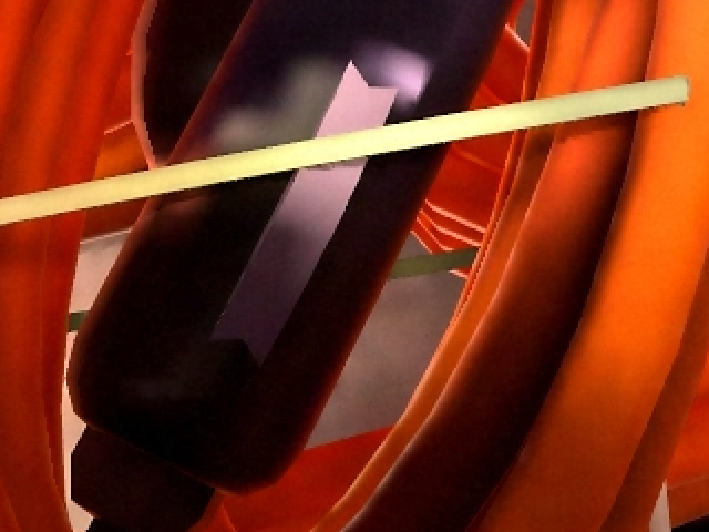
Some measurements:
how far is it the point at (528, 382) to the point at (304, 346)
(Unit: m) 0.017 metres
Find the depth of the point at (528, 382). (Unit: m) 0.115 metres
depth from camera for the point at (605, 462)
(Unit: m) 0.108 metres
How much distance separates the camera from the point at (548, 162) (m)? 0.122 metres
